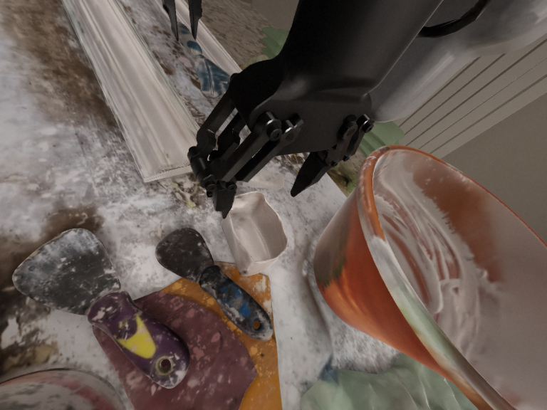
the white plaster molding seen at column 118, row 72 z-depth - 13.0 inches
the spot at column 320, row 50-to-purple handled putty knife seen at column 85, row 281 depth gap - 4.8 inches
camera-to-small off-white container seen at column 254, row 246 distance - 11.0 inches
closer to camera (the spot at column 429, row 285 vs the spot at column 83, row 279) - The spot at column 83, row 279
